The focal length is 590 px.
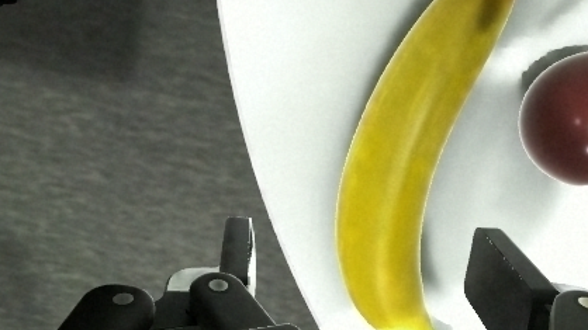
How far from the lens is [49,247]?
1.079 m

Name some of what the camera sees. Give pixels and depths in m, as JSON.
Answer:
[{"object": "yellow banana", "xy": [439, 54], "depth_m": 0.236}]

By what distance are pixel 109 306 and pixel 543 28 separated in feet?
0.750

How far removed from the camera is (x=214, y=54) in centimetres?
98.6

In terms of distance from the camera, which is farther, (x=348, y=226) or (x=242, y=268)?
(x=348, y=226)

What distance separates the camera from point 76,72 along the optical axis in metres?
0.983

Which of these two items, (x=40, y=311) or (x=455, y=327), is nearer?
(x=455, y=327)

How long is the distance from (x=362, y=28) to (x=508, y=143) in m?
0.086

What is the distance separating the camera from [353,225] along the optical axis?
0.840 ft

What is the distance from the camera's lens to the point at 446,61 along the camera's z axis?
0.235m

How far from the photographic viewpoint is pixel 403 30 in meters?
0.264

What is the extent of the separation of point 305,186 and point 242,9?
0.086m

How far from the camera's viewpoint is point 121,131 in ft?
3.339

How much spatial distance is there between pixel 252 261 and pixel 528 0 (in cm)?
19.0

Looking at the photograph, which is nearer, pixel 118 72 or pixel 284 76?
pixel 284 76

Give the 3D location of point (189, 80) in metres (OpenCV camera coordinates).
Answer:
(-0.178, -0.143, 0.997)

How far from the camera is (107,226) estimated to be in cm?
107.1

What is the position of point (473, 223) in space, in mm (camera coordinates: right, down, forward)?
(86, 29, 293)
